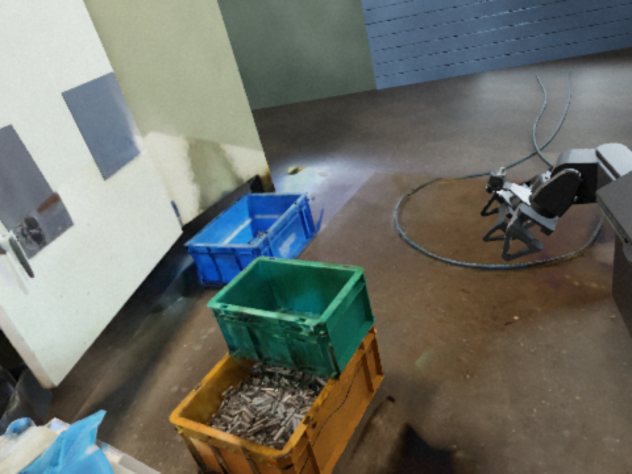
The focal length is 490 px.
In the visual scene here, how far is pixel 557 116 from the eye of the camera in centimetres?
252.5

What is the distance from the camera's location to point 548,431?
0.98 meters

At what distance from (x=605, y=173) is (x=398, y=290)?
911 mm

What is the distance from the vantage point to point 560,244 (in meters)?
1.53

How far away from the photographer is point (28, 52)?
1.20 meters

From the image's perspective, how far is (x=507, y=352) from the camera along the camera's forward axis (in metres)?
1.20

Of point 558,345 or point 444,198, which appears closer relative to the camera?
point 558,345

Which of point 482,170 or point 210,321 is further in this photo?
point 482,170

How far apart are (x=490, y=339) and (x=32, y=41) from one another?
133.5 centimetres

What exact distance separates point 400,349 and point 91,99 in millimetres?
1073

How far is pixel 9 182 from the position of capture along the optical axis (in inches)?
43.01

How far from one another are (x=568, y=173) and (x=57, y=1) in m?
1.30

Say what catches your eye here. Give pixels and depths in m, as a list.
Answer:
- blue plastic crate (221,262): 1.769 m
- green plastic crate (286,320): 0.994 m
- yellow plastic crate (229,368): 1.173 m

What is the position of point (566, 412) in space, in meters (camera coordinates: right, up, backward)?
(0.536, -0.376, -1.008)

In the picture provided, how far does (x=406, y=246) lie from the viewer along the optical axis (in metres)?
1.75

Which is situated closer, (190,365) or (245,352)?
(245,352)

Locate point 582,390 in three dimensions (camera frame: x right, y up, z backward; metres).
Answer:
(0.592, -0.341, -1.044)

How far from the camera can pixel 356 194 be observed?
2261mm
